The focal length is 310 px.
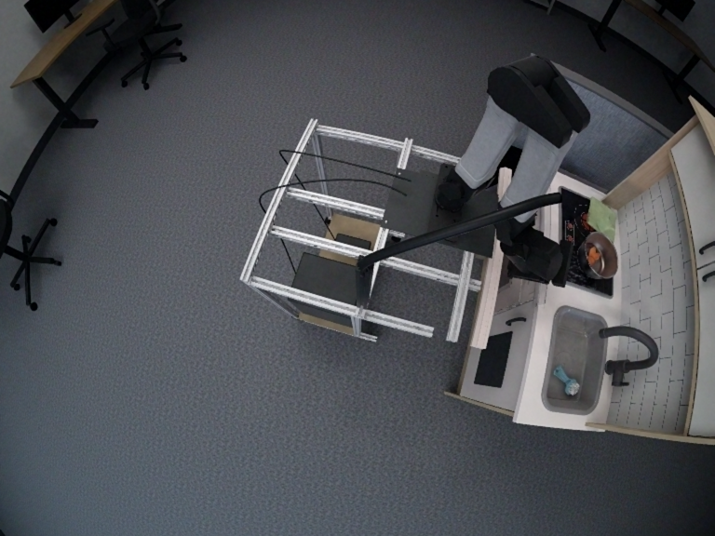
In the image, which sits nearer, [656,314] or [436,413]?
[656,314]

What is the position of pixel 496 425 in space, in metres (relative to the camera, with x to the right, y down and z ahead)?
(0.584, 0.662, 1.102)

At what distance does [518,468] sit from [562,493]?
13.52 inches

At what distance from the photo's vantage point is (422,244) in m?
0.308

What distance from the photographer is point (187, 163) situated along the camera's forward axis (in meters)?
1.496

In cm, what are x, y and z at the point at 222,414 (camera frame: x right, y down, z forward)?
(-56.5, 61.5, 112.5)

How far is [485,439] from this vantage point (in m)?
1.086

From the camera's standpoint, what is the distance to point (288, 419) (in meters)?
1.126

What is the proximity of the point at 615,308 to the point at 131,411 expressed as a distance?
1909 millimetres

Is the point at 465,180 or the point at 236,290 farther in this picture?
the point at 236,290

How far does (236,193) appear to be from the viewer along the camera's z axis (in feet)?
4.683

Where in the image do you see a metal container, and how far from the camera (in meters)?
[600,243], 0.628 meters

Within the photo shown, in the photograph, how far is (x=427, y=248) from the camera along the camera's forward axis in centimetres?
133.2

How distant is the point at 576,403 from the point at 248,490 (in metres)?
1.252

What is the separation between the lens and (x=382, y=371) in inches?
46.56

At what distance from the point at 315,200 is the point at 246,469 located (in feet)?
3.669

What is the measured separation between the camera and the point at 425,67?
170.7 cm

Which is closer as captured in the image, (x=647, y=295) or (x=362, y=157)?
(x=647, y=295)
